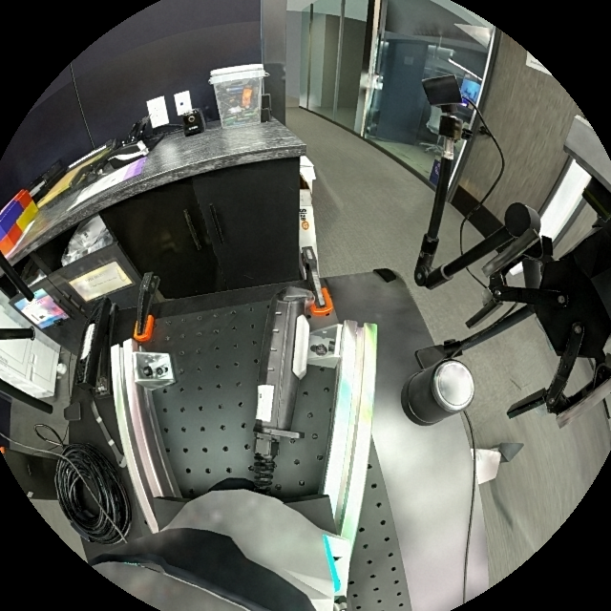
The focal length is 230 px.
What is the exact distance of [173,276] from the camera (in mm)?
773

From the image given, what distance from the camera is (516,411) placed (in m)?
0.121

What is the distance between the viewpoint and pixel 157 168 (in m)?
0.477

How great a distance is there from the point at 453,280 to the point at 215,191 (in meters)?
1.575

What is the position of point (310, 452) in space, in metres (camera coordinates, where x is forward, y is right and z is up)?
(0.218, 0.006, -0.160)

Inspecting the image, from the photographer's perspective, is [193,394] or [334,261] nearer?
[193,394]

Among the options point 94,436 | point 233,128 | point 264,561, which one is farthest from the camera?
point 233,128

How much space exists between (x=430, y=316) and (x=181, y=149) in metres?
1.452

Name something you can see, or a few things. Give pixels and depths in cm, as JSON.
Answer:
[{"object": "clear plastic bucket", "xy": [227, 102], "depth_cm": 57.2}, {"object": "dark grey tapered container", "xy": [452, 391], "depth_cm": 19.8}]

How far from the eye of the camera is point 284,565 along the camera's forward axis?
2.64 inches

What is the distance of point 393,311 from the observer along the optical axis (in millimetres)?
337

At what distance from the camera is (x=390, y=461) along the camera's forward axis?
0.220 m

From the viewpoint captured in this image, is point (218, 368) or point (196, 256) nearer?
point (218, 368)

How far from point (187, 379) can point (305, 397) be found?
149mm

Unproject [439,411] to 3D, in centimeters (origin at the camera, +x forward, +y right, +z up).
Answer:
(19.9, 14.1, -11.2)

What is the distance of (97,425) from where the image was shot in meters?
0.213

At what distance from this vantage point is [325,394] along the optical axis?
25.6 centimetres

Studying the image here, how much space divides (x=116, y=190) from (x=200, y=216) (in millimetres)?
274
